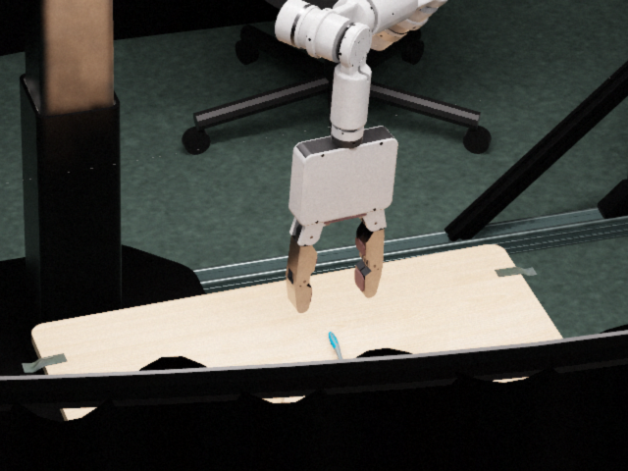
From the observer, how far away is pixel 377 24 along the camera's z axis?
420.6 cm

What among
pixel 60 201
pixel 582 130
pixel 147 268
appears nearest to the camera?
pixel 60 201

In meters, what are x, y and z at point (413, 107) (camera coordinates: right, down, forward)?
(0.208, -0.268, 5.976)

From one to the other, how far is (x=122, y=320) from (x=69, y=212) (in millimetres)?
368

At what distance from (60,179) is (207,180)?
1182 mm

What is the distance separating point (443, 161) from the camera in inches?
235.58

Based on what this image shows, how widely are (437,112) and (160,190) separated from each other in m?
0.603

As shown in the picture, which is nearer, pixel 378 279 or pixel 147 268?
pixel 378 279

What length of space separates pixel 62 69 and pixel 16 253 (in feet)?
3.665

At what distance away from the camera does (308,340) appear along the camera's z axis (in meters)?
4.457

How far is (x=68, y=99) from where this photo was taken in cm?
467.0

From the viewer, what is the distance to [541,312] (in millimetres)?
4536

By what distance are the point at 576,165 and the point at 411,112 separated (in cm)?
38.9

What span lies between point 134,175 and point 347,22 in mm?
1872

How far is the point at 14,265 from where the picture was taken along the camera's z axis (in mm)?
5212

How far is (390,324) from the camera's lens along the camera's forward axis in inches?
177.10

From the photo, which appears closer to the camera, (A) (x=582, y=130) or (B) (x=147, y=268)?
(B) (x=147, y=268)

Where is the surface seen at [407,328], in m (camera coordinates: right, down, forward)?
(0.147, 0.146, 4.492)

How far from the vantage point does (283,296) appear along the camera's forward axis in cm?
454.7

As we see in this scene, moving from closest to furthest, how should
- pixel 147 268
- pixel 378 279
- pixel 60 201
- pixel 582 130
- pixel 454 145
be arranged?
pixel 378 279 → pixel 60 201 → pixel 147 268 → pixel 582 130 → pixel 454 145

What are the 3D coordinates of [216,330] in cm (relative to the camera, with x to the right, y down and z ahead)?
(-15.3, 14.8, 447.1)

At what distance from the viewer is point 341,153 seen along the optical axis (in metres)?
4.186

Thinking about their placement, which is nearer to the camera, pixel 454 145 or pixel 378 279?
pixel 378 279
